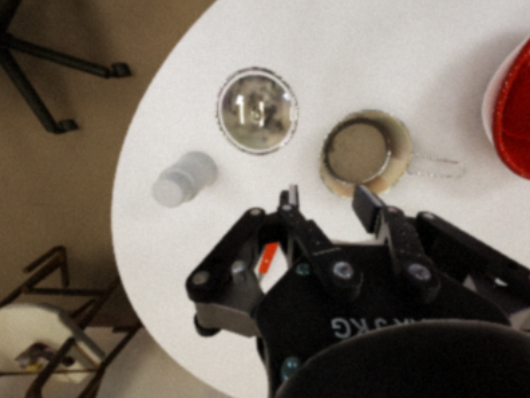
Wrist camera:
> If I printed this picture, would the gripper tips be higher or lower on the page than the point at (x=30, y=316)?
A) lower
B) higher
B) higher
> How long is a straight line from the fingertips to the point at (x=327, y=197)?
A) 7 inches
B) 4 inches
B) 4 inches
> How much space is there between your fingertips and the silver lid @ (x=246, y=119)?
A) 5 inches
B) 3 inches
A) 5 inches
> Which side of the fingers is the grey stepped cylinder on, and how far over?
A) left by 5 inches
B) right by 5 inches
A) left by 5 inches
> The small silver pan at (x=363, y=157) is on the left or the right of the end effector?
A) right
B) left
A) right
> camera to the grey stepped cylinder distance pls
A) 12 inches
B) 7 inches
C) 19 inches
B) 7 inches
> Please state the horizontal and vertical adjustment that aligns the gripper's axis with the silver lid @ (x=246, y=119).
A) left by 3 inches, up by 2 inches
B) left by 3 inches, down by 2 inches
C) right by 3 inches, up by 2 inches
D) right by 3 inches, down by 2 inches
A) left by 3 inches, up by 2 inches
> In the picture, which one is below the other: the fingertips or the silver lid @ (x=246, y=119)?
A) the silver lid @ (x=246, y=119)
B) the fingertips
B) the fingertips
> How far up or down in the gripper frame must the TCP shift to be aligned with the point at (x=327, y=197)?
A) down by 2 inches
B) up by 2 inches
A) down by 2 inches
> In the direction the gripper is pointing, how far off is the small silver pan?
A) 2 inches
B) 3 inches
B) 3 inches
